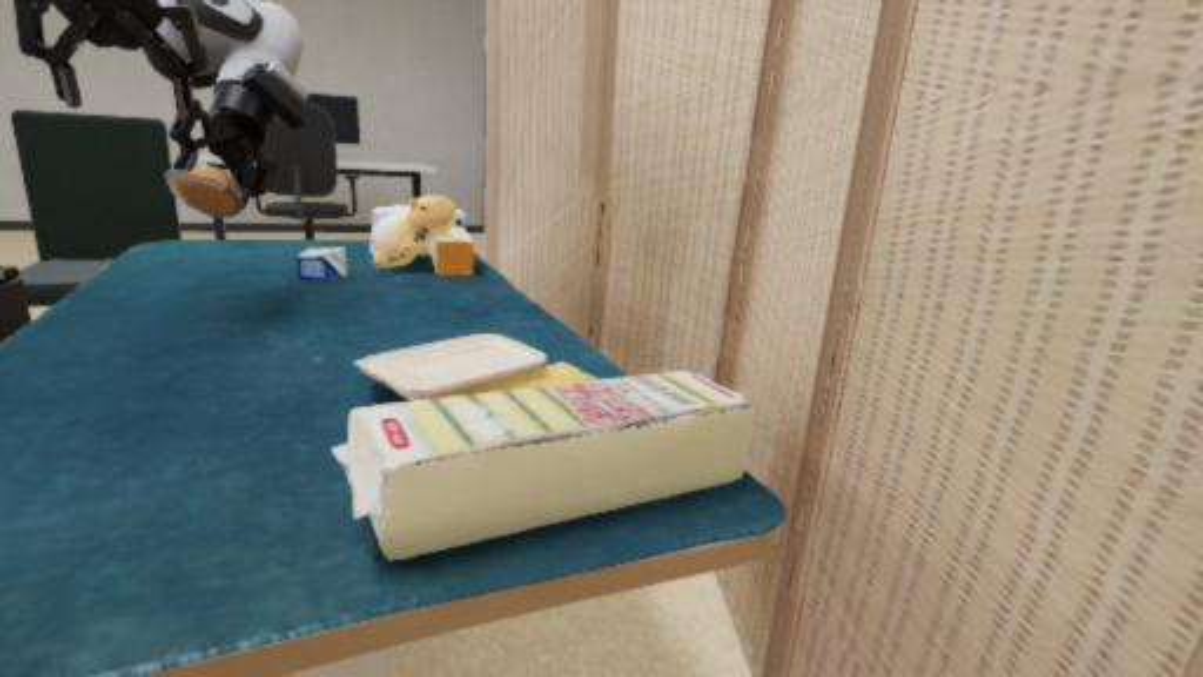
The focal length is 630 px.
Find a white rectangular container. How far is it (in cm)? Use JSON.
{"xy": [438, 367], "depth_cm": 68.9}
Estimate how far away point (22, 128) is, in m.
2.038
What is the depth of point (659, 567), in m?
0.453
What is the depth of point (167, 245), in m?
1.383
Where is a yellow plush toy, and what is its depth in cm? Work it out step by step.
Pixel: (393, 240)
Edges: (373, 258), (446, 199)
Size in the image = sqrt((446 - 373)**2 + (258 - 199)**2) = 94 px
Actual size ~ 19.4 cm
Depth = focal length * actual size / size in the image = 630 * 19.4 / 94 = 130.0 cm
